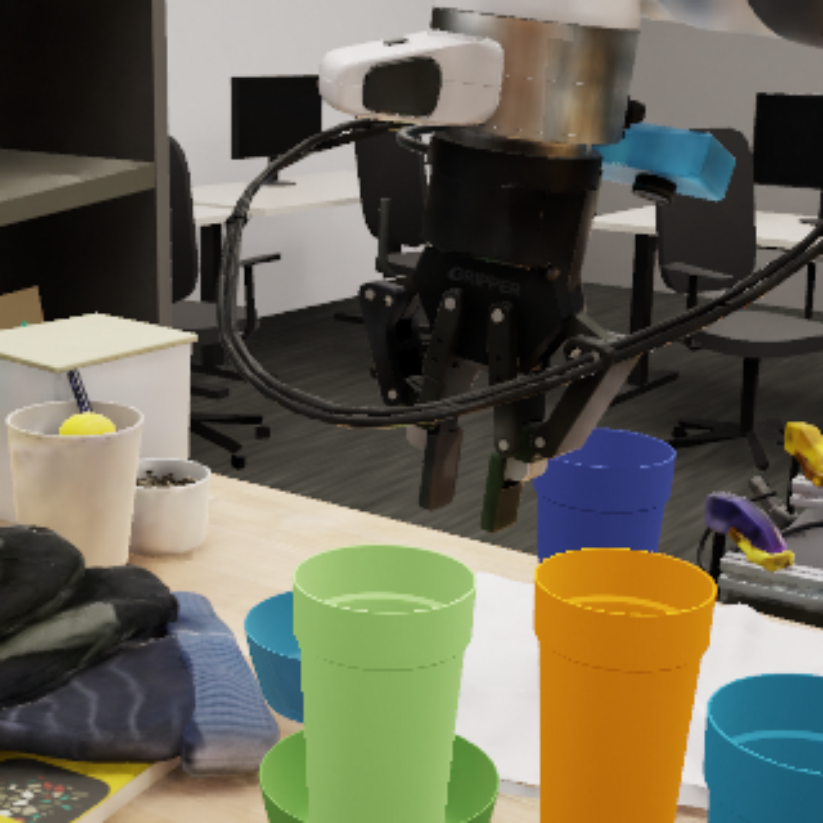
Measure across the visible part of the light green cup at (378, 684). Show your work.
Real size ≈ 7.6 cm
Endpoints: (301, 684), (460, 684)
Apparent size = 460 − 301 = 159 px
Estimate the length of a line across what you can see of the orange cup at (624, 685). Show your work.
Real size ≈ 7.5 cm
Endpoints: (540, 685), (696, 685)
Apparent size = 696 − 540 = 156 px
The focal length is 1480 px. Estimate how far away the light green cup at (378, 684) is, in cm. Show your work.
Depth = focal length × real size / apparent size = 1480 × 7.6 / 159 = 70.7 cm
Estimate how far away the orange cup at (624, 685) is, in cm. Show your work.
Depth = focal length × real size / apparent size = 1480 × 7.5 / 156 = 71.2 cm
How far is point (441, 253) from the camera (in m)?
0.660
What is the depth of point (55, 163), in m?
2.238
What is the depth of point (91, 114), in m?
2.259
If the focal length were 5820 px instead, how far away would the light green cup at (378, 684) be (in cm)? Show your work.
Depth = focal length × real size / apparent size = 5820 × 7.6 / 159 = 278.2 cm
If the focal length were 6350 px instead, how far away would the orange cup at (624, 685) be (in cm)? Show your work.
Depth = focal length × real size / apparent size = 6350 × 7.5 / 156 = 305.3 cm
